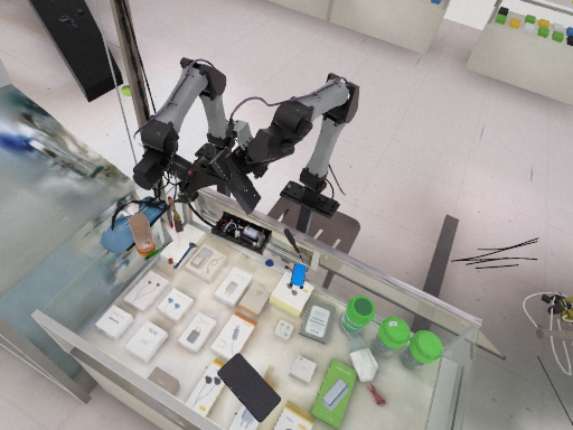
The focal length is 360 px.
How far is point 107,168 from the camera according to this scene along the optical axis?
138.3 cm

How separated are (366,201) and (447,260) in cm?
61.4

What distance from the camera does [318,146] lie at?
112.8 centimetres

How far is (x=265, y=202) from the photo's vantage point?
2.299 metres

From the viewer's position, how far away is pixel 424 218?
2.378m

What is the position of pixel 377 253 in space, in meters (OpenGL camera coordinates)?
(0.540, -0.228, -2.148)

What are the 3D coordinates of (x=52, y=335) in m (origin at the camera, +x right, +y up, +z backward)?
(-0.668, -0.343, -1.035)

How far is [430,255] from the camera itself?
2.187 meters

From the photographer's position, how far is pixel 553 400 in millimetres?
1721

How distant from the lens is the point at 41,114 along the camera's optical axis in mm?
1527

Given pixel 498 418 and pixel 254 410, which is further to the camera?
pixel 498 418

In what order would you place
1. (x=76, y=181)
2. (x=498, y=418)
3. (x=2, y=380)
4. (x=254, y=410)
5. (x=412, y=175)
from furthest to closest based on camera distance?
(x=412, y=175)
(x=498, y=418)
(x=2, y=380)
(x=76, y=181)
(x=254, y=410)

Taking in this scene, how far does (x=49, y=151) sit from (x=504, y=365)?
226.0 cm

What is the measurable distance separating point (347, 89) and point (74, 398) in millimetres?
1580

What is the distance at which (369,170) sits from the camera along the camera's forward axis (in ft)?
8.589

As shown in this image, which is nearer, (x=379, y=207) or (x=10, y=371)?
(x=10, y=371)

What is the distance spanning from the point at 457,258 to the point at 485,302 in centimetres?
29.9
